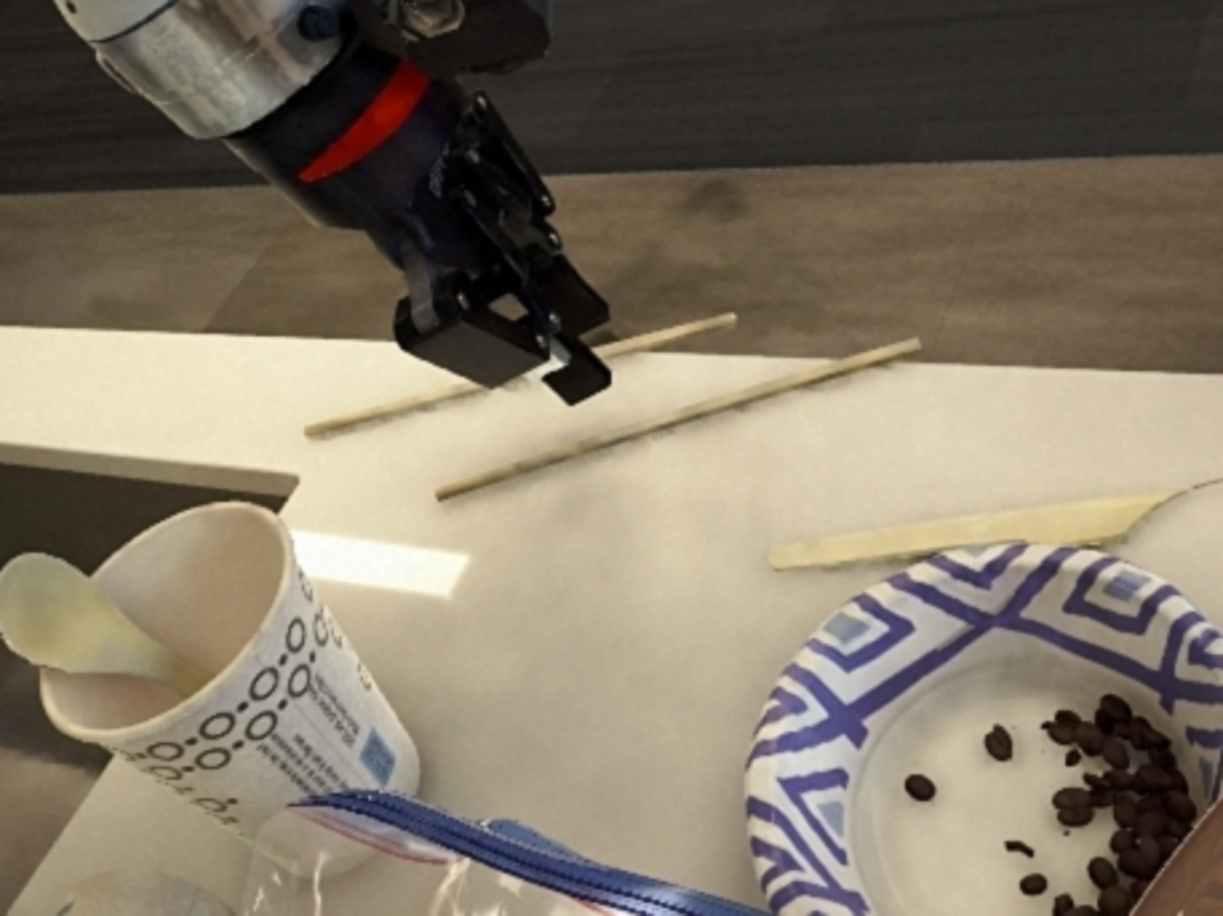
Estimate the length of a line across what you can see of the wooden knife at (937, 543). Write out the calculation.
True span ≈ 13.4 cm
Opposite edges: (772, 568), (1153, 511)
Span in pixels = √((1153 - 772)² + (568 - 511)²) = 385 px
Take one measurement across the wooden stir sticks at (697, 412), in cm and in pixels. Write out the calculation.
True span ≈ 21.4 cm
Opposite edges: (435, 493), (919, 344)
Span in pixels = √((919 - 435)² + (493 - 344)²) = 506 px
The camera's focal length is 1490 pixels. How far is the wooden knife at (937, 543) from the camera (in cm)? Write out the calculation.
Depth = focal length · true span / span in pixels = 1490 · 13.4 / 385 = 51.9 cm
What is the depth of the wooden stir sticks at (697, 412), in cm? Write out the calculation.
Depth = focal length · true span / span in pixels = 1490 · 21.4 / 506 = 63.0 cm
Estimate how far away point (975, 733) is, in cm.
46.6
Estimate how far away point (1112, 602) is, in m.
0.448
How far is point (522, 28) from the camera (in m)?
0.442
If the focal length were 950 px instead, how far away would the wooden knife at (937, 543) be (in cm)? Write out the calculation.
Depth = focal length · true span / span in pixels = 950 · 13.4 / 385 = 33.1 cm
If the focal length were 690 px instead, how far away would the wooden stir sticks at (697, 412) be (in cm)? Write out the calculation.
Depth = focal length · true span / span in pixels = 690 · 21.4 / 506 = 29.2 cm
